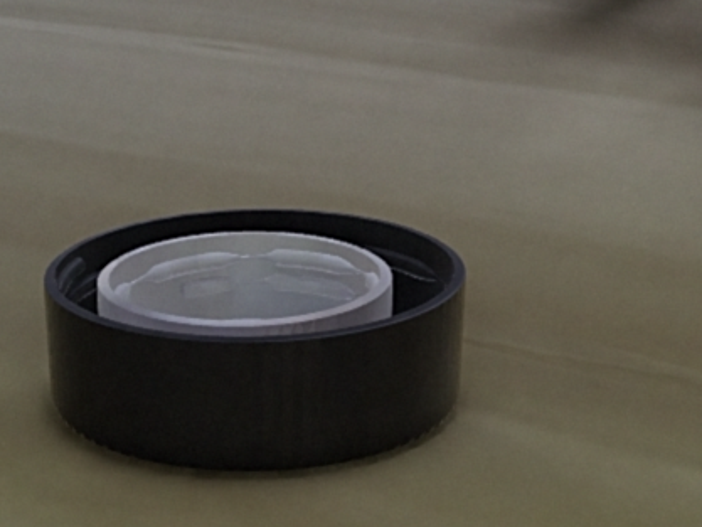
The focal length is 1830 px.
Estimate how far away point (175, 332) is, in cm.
17.2
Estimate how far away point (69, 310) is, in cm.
17.9
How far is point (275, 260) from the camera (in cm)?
20.1
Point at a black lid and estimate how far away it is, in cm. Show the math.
Location: (394, 404)
Endpoints: (47, 340), (462, 340)
Apparent size = 462 - 47 = 415 px
Physical size ~ 4.1 cm
Distance from the camera = focal length * physical size / apparent size = 1830 * 4.1 / 415 = 18.1 cm
